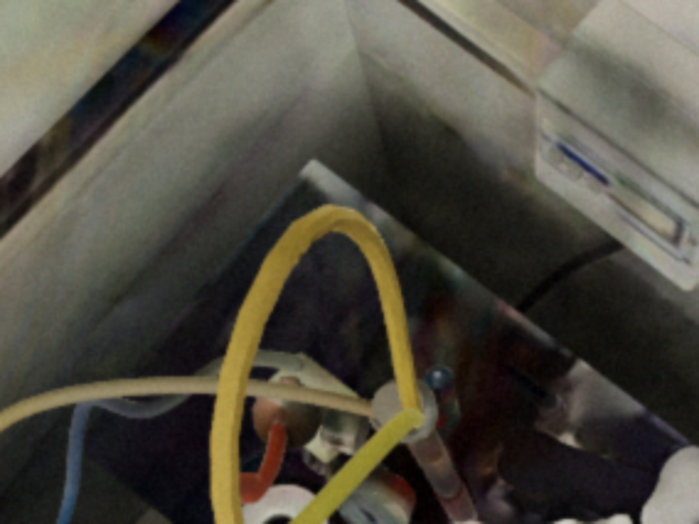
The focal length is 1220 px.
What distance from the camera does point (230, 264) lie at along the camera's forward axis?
4.067 ft

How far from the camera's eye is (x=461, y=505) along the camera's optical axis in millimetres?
991

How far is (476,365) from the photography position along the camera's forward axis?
1166mm

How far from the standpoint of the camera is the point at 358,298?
1.21 metres

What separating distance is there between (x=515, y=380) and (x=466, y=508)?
166mm

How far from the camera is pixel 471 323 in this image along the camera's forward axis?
1.18 meters

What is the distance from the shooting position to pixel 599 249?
126.5 centimetres

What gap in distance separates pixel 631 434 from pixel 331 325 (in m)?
0.31

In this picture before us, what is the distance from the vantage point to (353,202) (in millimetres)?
1244

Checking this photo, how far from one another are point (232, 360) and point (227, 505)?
0.05 m

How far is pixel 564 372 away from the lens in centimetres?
115.1

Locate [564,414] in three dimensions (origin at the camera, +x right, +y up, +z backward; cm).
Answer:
(20.3, -14.4, -113.6)

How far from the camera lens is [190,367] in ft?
3.96

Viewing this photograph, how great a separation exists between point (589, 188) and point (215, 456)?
2.009ft

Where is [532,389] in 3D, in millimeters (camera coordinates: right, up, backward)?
(171, -120, -1129)

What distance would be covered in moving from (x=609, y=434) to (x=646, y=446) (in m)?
0.04

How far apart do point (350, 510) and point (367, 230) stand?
0.54 meters

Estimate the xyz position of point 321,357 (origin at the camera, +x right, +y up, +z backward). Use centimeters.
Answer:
(-2.7, -9.4, -119.1)
